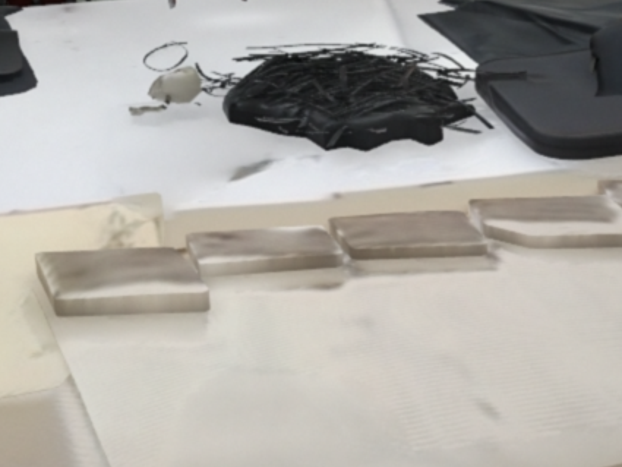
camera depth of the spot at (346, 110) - 2.58 metres
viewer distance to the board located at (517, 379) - 1.93 metres
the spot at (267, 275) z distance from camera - 2.19 metres
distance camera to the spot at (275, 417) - 1.88 metres
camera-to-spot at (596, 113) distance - 2.54 metres
